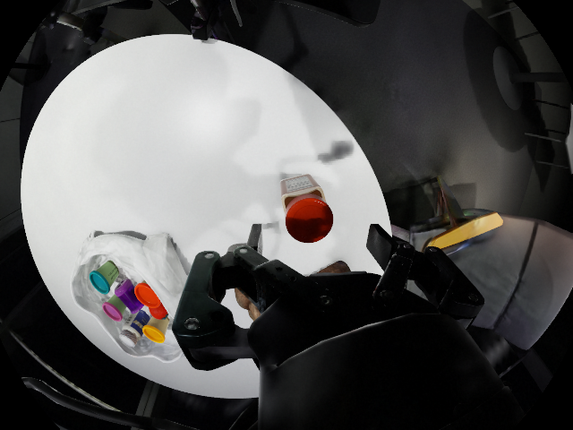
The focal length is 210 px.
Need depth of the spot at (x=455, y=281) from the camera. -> 8.3cm.
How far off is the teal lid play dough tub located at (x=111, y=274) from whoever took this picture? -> 29.6cm.
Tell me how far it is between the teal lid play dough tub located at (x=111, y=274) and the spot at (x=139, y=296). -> 8.2cm.
